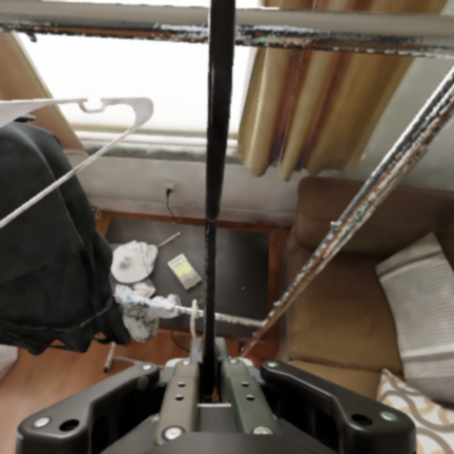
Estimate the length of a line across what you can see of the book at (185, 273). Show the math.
Physical span ≈ 17.5 cm
Endpoints: (175, 258), (194, 285)
Span in the image = √((194 - 175)² + (285 - 258)²) = 33 px
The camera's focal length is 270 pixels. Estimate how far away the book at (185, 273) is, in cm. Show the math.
Distance from the camera = focal length × physical span / span in the image = 270 × 17.5 / 33 = 143.2 cm
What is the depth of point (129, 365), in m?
1.54
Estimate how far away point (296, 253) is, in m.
1.39
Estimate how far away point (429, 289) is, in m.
1.09
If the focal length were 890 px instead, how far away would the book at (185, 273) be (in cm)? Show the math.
Distance from the camera = focal length × physical span / span in the image = 890 × 17.5 / 33 = 472.0 cm
